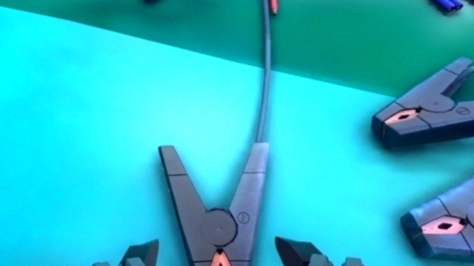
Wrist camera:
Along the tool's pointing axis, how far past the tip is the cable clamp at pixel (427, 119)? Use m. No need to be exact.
0.04 m from the fingertips.
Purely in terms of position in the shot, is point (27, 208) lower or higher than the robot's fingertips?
In the shot, point (27, 208) appears higher than the robot's fingertips.
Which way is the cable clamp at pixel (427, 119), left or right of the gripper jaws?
Pretty sure it's right.
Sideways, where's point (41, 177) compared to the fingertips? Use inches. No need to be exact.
Estimate: 6 in to the left.
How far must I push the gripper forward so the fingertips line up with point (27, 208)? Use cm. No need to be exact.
About 4 cm along the axis.
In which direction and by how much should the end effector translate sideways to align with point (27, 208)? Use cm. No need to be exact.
About 15 cm to the left, I think.
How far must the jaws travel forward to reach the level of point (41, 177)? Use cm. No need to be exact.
6 cm along the approach axis.
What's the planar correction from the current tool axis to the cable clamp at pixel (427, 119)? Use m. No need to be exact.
Move the gripper 0.16 m to the right and 0.08 m up.
